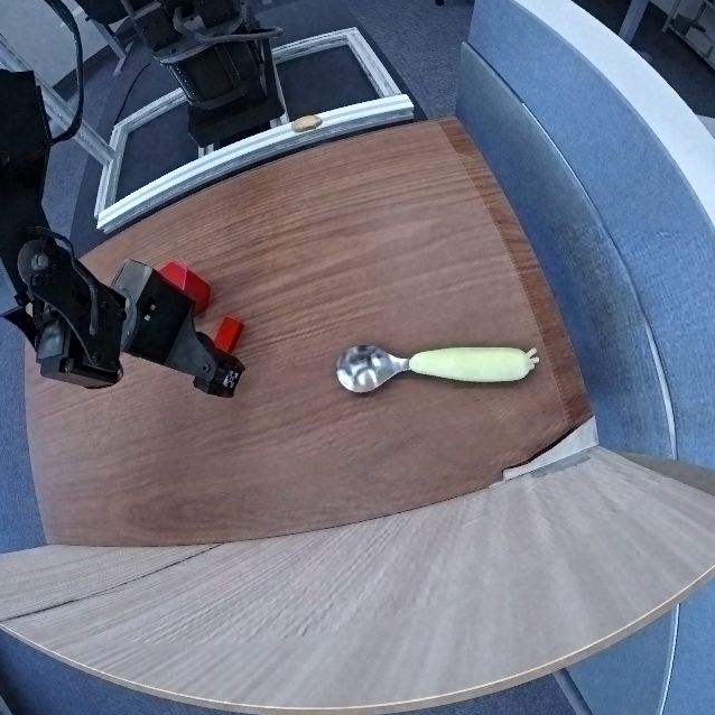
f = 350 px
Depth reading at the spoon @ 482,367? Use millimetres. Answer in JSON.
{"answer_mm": 234}
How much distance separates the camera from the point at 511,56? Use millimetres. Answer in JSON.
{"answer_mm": 266}
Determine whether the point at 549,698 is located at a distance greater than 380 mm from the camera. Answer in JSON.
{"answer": true}
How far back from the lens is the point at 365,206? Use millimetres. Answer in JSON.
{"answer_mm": 284}
